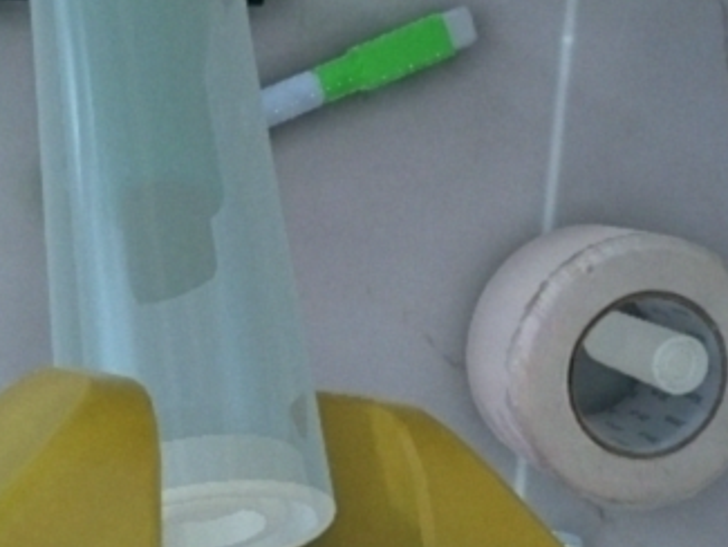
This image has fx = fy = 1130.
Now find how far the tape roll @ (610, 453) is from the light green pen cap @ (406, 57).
about 112 mm
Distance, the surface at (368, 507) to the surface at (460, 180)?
about 251 mm
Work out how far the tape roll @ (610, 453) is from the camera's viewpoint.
about 285 mm
